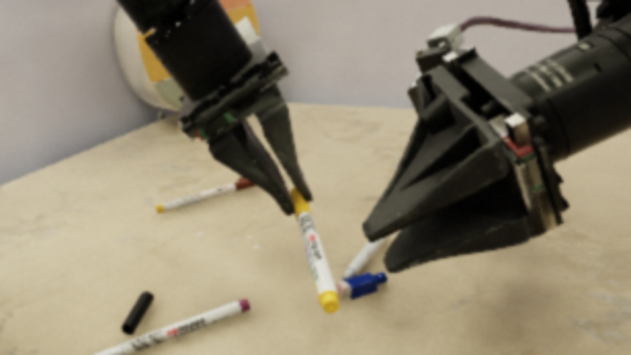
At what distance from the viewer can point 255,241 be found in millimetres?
461

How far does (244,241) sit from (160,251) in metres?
0.086

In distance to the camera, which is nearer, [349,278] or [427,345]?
[427,345]

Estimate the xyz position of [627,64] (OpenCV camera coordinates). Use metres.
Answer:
(0.150, -0.053, 0.278)

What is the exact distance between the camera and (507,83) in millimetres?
285

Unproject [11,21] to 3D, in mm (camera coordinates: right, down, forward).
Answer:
(-493, -249, 705)

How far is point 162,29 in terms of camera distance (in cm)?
30.2

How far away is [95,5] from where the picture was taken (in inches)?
33.15

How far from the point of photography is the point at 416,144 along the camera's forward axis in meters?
0.304

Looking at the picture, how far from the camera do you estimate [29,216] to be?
54.5cm

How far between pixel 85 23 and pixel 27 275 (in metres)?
0.572

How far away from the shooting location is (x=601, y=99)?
0.916 feet

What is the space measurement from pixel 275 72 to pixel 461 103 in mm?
112

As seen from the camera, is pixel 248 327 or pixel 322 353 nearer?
pixel 322 353

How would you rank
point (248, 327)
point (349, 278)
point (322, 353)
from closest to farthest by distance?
point (322, 353) → point (248, 327) → point (349, 278)

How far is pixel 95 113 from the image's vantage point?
2.785 ft

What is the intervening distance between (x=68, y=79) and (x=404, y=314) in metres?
0.737
